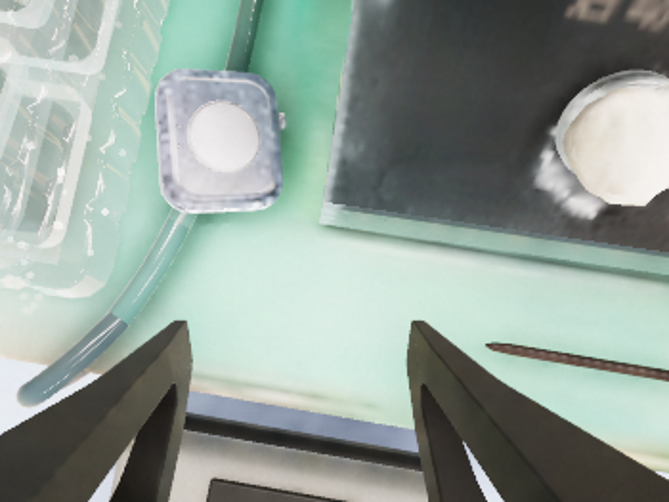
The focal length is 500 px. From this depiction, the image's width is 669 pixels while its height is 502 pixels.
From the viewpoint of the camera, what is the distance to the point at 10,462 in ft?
0.19

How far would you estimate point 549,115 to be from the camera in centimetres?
11.1

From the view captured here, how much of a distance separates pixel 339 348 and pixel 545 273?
0.07m

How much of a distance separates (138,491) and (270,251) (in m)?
0.09

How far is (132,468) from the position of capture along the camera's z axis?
9.8 centimetres

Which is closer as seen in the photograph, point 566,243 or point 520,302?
point 566,243

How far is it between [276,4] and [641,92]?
125 mm

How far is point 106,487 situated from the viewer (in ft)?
2.76

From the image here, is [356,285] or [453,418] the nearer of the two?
[453,418]

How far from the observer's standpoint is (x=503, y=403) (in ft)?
0.26

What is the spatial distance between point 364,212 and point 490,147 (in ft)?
0.11

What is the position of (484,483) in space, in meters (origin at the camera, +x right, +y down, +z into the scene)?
(0.254, 0.398, 0.886)

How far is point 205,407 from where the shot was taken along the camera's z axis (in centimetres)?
86.7

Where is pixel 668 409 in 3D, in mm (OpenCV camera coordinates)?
(106, 50, 167)

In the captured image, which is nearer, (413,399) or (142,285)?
(413,399)

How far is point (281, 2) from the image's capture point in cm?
17.4

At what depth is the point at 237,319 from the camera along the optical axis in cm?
16.1
